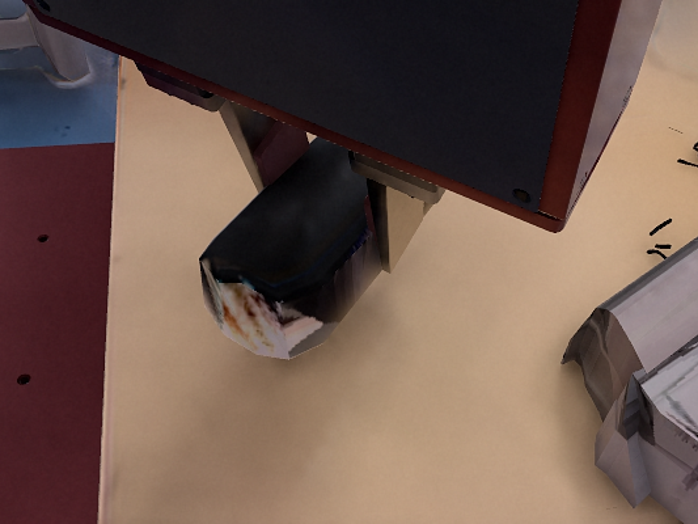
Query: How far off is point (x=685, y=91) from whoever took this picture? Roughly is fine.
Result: 43 cm
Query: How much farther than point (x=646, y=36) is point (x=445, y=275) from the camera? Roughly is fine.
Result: 16 cm
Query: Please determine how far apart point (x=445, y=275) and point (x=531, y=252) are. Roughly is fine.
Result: 4 cm
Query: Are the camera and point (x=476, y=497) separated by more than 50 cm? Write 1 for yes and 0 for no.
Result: 0
